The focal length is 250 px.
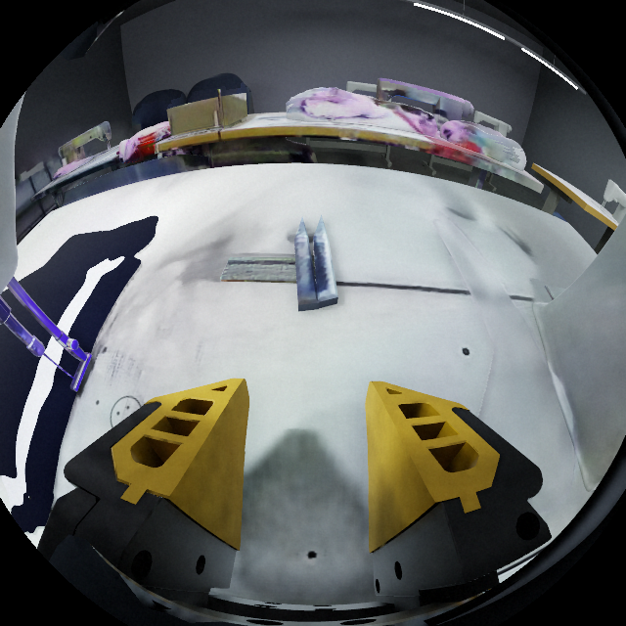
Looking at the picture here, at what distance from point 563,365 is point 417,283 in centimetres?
12.8

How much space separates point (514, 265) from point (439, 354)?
0.158 meters

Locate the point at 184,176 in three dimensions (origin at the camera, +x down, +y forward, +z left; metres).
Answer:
(-0.214, 0.317, 0.202)

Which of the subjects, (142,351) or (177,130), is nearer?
(142,351)

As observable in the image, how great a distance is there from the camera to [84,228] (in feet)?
0.786

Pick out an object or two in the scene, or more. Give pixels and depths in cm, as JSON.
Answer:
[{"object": "thread snips", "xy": [313, 299], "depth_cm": 14.4}]

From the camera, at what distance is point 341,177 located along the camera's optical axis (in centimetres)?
29.0

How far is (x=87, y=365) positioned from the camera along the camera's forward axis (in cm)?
11.3

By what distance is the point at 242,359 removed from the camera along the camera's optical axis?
0.127m

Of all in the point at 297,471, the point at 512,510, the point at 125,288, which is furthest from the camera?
the point at 125,288

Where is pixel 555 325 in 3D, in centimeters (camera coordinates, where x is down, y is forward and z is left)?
(0.9, 12.6, -18.3)

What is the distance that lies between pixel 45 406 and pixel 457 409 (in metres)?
0.229

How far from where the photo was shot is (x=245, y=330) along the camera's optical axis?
5.48 inches

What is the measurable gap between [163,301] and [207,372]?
69mm

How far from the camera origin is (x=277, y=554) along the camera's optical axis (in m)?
0.068

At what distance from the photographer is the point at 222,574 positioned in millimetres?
41

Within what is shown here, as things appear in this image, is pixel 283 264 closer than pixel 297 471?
No

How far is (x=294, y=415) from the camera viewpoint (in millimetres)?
109
